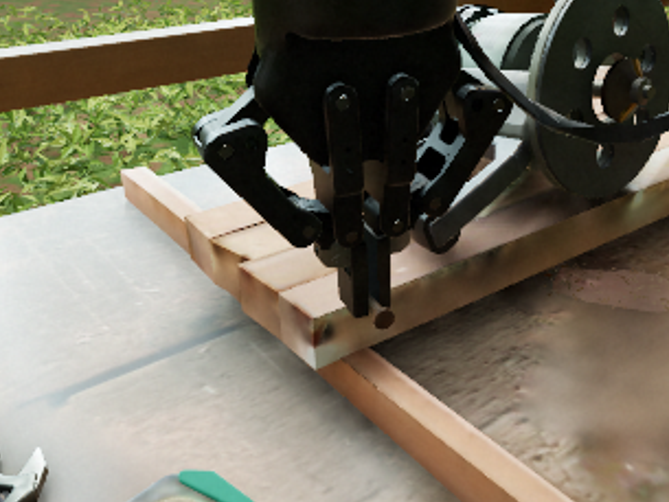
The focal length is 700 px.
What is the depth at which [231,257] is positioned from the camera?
46.9 cm

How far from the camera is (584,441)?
38.1cm

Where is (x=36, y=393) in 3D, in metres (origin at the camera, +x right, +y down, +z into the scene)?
(-0.185, 0.088, 0.444)

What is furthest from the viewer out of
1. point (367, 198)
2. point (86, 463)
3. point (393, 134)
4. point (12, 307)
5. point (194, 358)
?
point (12, 307)

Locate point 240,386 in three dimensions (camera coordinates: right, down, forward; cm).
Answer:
(-5.8, 8.5, 44.0)

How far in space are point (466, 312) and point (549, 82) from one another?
16.8cm

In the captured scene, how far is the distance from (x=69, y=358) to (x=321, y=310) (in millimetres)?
189

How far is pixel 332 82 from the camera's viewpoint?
0.256 metres

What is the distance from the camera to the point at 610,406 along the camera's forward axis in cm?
40.5

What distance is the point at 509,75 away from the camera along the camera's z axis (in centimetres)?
48.7

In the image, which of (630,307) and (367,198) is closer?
(367,198)

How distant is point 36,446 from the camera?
40.3cm

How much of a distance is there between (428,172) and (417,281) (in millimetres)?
126

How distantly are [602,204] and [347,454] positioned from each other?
0.270m

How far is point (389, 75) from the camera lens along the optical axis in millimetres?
262

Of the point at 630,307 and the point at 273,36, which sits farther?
the point at 630,307

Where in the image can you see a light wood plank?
(266, 286)

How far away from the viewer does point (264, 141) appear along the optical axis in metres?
0.254
